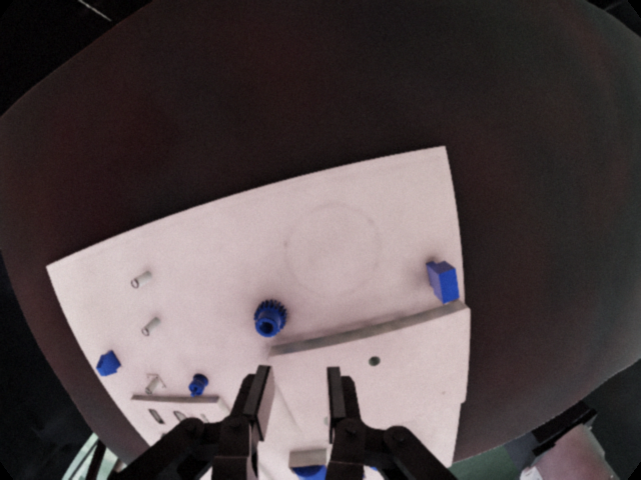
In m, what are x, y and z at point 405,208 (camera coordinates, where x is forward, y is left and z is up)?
(0.166, -0.054, 0.020)

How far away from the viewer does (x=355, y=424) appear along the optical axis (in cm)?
8.8

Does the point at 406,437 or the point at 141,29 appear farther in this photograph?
the point at 141,29

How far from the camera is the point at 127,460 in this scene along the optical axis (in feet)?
0.90

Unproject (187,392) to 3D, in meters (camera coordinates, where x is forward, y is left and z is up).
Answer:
(0.203, 0.125, -0.143)

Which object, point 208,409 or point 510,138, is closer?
point 510,138

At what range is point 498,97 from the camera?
0.501 ft

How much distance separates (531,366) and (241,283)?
0.31 metres

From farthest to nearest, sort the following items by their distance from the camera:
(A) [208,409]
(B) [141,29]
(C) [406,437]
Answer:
(A) [208,409] > (B) [141,29] > (C) [406,437]

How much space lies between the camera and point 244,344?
0.617 ft

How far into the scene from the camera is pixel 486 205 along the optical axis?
17.1cm

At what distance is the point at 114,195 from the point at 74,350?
21.7cm

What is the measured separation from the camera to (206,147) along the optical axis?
16.3cm

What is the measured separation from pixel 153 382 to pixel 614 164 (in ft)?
1.74

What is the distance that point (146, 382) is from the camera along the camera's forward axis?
0.20 m

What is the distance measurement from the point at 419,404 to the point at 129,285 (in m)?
0.26

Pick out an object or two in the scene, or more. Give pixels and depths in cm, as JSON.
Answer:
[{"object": "small blue gear", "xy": [267, 315], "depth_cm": 16.3}, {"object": "small blue block", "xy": [106, 360], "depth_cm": 18.1}]

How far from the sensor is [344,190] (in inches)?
6.44
